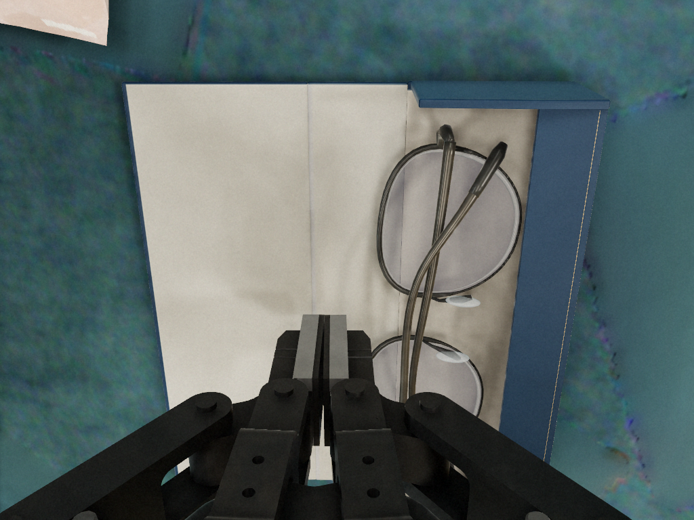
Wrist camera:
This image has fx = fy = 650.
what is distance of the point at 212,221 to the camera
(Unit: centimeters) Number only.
21
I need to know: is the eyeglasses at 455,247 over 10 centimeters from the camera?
yes
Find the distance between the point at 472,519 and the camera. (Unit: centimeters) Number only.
14
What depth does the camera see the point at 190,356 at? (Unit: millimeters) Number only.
230
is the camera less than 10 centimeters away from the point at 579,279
no
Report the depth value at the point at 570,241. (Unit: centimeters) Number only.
18
